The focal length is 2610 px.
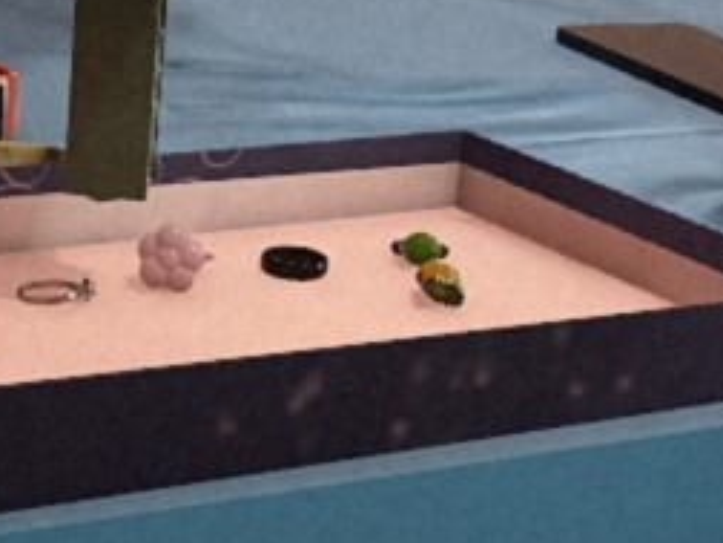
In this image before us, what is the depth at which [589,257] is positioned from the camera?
2.829 ft

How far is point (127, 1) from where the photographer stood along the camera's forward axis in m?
0.738

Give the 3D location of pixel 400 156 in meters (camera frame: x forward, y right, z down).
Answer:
(0.898, 0.013, -0.039)

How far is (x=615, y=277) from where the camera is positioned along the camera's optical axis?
853mm

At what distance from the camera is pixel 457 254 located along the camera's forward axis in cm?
86.3

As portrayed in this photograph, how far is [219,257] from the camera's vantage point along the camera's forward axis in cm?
83.5

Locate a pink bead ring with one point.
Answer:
(185, 254)

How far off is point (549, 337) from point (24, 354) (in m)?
0.146

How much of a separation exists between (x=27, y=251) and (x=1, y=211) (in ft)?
0.058

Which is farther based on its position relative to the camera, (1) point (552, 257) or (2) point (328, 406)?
(1) point (552, 257)

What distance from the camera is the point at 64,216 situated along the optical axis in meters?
0.826

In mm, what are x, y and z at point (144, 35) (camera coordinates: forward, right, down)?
(741, -62, -67)

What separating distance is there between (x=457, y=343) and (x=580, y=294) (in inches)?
5.97

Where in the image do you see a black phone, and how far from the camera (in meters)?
(695, 79), 1.131 meters

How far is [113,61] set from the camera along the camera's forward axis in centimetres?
74.4

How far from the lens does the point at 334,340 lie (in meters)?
0.765

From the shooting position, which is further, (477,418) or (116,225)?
(116,225)

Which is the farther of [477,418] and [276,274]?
[276,274]

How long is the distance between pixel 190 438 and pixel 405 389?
6.5 cm
